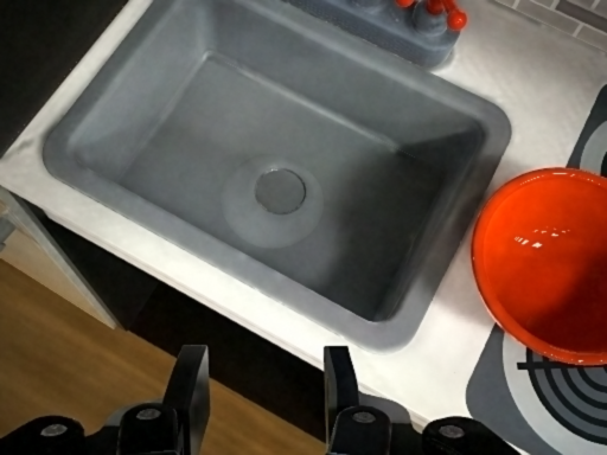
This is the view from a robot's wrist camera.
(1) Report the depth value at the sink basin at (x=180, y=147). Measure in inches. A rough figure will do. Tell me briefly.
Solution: The sink basin at (x=180, y=147) sits 20 in from the camera.
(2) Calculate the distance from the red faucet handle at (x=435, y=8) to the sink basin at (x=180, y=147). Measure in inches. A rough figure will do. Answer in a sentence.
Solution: The Euclidean distance from the red faucet handle at (x=435, y=8) to the sink basin at (x=180, y=147) measures 8 in.
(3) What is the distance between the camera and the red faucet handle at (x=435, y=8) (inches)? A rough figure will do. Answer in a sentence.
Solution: Relative to the camera, the red faucet handle at (x=435, y=8) sits at a depth of 17 in.
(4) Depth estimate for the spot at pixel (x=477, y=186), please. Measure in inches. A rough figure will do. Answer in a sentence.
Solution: From the viewpoint of this photo, the spot at pixel (x=477, y=186) is 17 in away.
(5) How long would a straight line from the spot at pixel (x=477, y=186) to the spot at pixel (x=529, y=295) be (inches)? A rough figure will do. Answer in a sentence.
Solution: The spot at pixel (x=477, y=186) and the spot at pixel (x=529, y=295) are 3 in apart.
